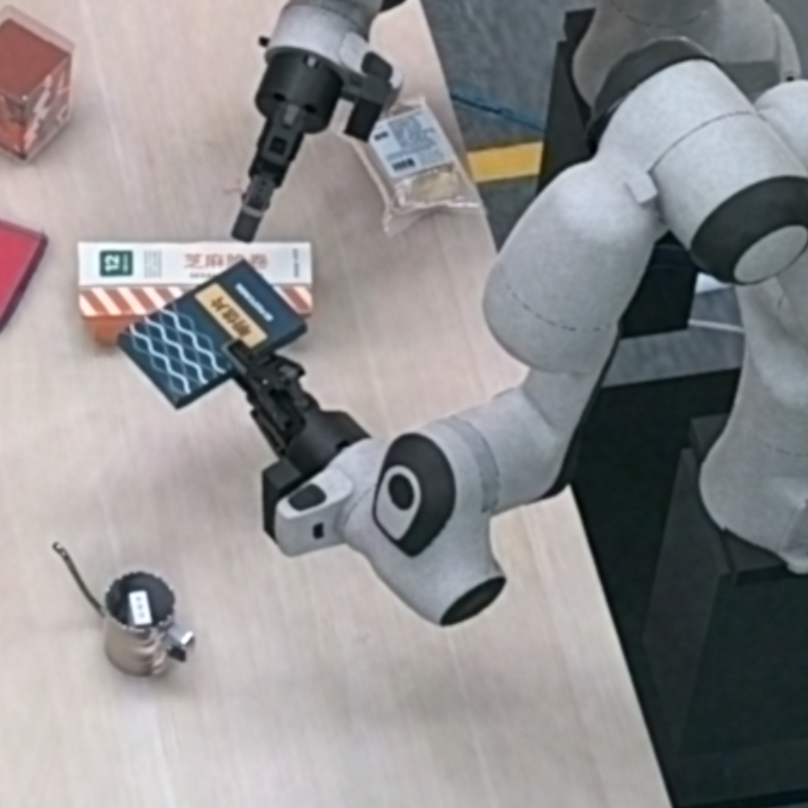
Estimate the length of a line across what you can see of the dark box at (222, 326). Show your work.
Physical size ~ 14.9 cm
Endpoints: (144, 374), (278, 292)
Size in the image = sqrt((278 - 144)**2 + (374 - 292)**2) = 157 px
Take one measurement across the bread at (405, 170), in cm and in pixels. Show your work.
Physical size ~ 8.1 cm
Endpoints: (377, 186), (450, 147)
Size in the image = sqrt((450 - 377)**2 + (186 - 147)**2) = 83 px
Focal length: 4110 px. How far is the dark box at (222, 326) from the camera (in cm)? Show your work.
Distance from the camera = focal length * physical size / size in the image = 4110 * 14.9 / 157 = 390.1 cm
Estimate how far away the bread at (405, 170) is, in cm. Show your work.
Distance from the camera = focal length * physical size / size in the image = 4110 * 8.1 / 83 = 401.1 cm
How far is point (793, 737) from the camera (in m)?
4.100
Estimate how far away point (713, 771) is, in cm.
432.6
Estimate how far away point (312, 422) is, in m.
3.620
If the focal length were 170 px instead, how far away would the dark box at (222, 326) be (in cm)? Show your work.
Distance from the camera = focal length * physical size / size in the image = 170 * 14.9 / 157 = 16.1 cm
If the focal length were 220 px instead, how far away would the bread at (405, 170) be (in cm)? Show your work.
Distance from the camera = focal length * physical size / size in the image = 220 * 8.1 / 83 = 21.5 cm
